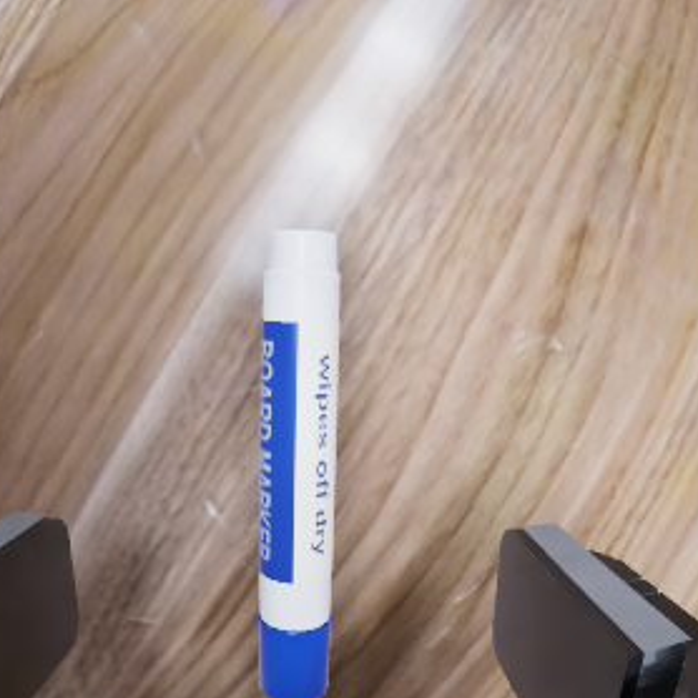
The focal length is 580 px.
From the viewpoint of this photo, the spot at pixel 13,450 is 5.3 inches away.
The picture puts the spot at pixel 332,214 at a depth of 5.2 inches.
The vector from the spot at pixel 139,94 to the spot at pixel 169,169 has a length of 0.9 inches.
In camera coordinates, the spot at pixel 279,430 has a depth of 4.7 inches.
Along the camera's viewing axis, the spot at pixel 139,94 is 5.1 inches out.
